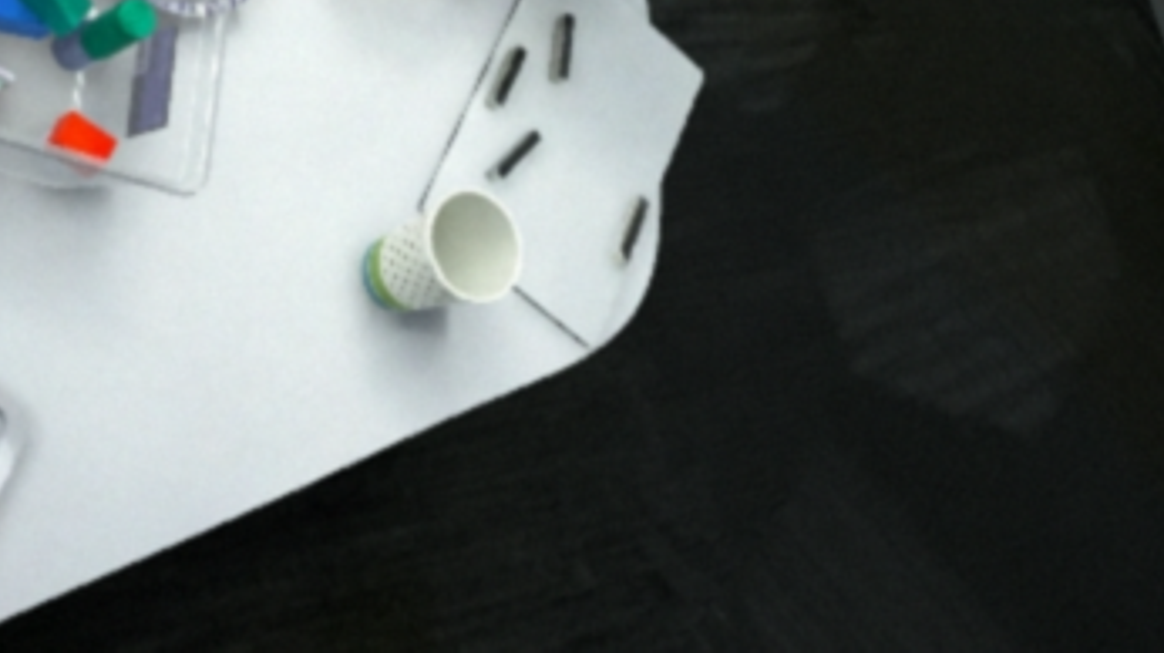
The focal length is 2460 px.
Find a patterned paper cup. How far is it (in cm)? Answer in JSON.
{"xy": [455, 264], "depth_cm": 193.4}
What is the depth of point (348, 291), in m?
1.916
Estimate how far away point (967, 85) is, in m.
3.701
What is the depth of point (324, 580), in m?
2.733
